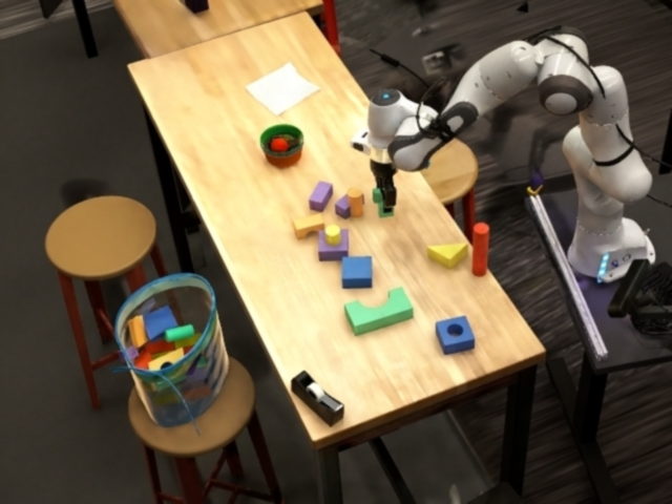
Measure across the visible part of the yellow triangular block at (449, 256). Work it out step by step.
Actual span ≈ 9.5 cm
Edge pixels: (427, 256), (465, 256)
Span in the image = 465 − 427 = 38 px
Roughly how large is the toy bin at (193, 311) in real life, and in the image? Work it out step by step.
Actual span ≈ 39.8 cm
Edge pixels: (163, 427), (178, 274)
Span in the image = √((178 − 163)² + (427 − 274)²) = 154 px
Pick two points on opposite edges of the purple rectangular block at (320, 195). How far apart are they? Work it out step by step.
Actual span ≈ 8.6 cm
Edge pixels: (313, 209), (328, 182)
Span in the image = √((328 − 313)² + (209 − 182)²) = 31 px
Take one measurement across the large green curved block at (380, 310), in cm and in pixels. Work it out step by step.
Actual span ≈ 15.7 cm
Edge pixels: (348, 320), (410, 301)
Span in the image = √((410 − 348)² + (320 − 301)²) = 65 px
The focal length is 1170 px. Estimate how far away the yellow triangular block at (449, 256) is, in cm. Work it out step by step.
Depth = focal length × actual span / span in the image = 1170 × 9.5 / 38 = 292.5 cm
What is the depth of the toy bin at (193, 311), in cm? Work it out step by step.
Depth = focal length × actual span / span in the image = 1170 × 39.8 / 154 = 302.4 cm
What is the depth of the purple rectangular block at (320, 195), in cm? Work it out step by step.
Depth = focal length × actual span / span in the image = 1170 × 8.6 / 31 = 324.6 cm
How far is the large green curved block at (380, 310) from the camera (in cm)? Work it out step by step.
Depth = focal length × actual span / span in the image = 1170 × 15.7 / 65 = 282.6 cm
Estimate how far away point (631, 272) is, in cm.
252.8
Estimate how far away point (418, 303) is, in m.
2.870
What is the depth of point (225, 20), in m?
3.700
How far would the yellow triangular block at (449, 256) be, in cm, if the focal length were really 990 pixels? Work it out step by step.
Depth = focal length × actual span / span in the image = 990 × 9.5 / 38 = 247.5 cm
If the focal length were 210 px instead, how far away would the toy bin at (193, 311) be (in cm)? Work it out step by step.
Depth = focal length × actual span / span in the image = 210 × 39.8 / 154 = 54.3 cm
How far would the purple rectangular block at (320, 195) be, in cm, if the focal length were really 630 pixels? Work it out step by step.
Depth = focal length × actual span / span in the image = 630 × 8.6 / 31 = 174.8 cm
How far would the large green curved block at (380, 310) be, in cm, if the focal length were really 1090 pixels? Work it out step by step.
Depth = focal length × actual span / span in the image = 1090 × 15.7 / 65 = 263.3 cm
